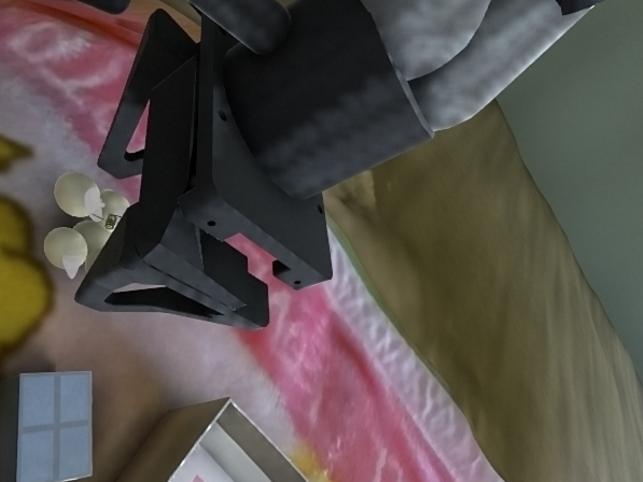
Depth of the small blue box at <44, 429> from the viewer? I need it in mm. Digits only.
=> 140
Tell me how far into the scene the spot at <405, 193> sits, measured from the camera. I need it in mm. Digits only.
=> 630
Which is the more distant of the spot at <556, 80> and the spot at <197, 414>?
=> spot at <556, 80>
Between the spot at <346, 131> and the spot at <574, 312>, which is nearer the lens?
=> spot at <346, 131>
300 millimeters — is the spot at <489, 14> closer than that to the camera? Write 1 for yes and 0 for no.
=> 1
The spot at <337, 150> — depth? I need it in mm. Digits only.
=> 140
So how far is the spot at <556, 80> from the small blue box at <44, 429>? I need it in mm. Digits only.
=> 1579
